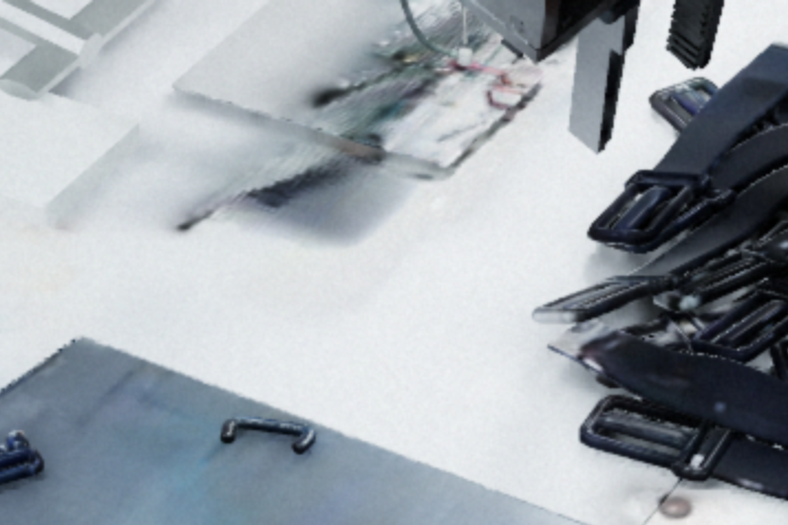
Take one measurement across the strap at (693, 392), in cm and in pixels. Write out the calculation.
Real size ≈ 1.9 cm
Edge pixels: (686, 414), (706, 355)
Size in pixels = √((706 − 686)² + (414 − 355)²) = 62 px
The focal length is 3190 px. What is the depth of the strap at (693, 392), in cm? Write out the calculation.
Distance = focal length × real size ÷ size in pixels = 3190 × 1.9 ÷ 62 = 97.8 cm
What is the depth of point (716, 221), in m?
1.015
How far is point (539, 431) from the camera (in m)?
0.950
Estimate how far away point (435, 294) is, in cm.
100.7
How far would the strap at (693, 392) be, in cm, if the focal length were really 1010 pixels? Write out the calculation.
Distance = focal length × real size ÷ size in pixels = 1010 × 1.9 ÷ 62 = 31.0 cm
